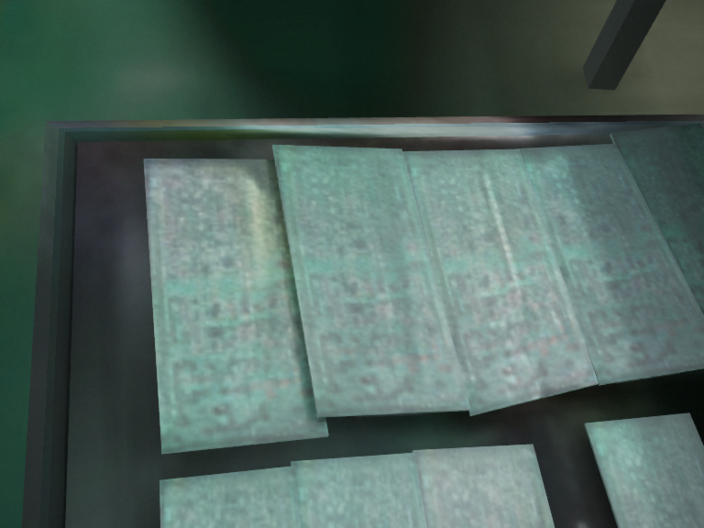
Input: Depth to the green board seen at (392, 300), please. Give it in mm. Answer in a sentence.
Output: Judging by eye, the green board seen at (392, 300) is 403mm from the camera.
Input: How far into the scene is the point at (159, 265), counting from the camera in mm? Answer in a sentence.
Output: Looking through the camera, the point at (159, 265) is about 390mm away.
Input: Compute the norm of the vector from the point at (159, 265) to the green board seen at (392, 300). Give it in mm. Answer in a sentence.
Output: The direct distance between the point at (159, 265) and the green board seen at (392, 300) works out to 111mm.
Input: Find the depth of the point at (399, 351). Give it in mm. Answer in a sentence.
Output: The point at (399, 351) is at a depth of 388mm.
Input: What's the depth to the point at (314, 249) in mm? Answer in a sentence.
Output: From the lens, the point at (314, 249) is about 408mm away.
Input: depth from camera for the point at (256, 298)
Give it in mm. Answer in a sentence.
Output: The camera is separated from the point at (256, 298) by 393mm.
